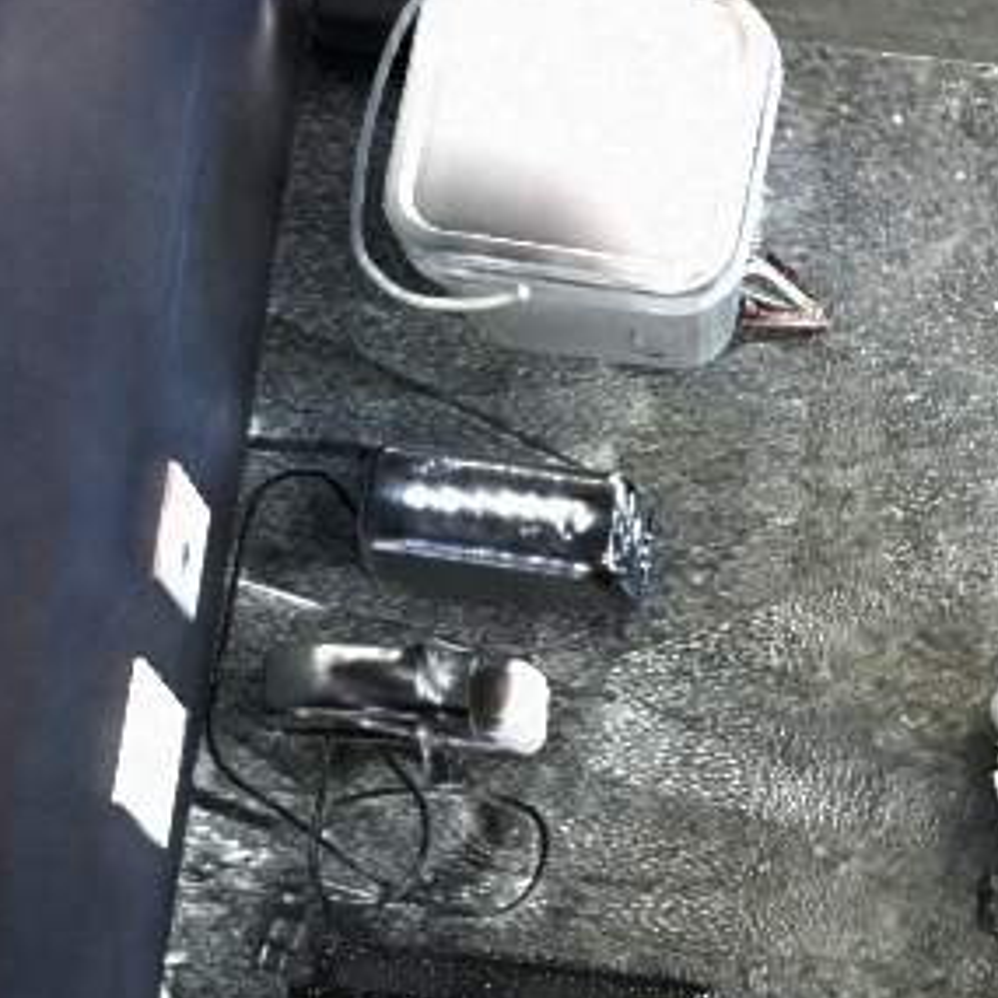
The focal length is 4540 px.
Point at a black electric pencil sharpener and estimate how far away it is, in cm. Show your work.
Location: (544, 534)
Endpoints: (360, 509), (650, 547)
Size in the image = √((650 - 360)² + (547 - 509)²) = 292 px
Real size ≈ 17.7 cm
Depth = focal length · real size / size in the image = 4540 · 17.7 / 292 = 275.2 cm
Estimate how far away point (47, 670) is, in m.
2.345
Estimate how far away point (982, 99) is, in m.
2.842
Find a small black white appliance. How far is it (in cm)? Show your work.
Location: (442, 716)
Endpoints: (259, 702), (545, 725)
Size in the image = √((545 - 259)² + (725 - 702)²) = 287 px
Real size ≈ 17.0 cm
Depth = focal length · real size / size in the image = 4540 · 17.0 / 287 = 268.9 cm
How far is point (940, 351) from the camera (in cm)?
280.9
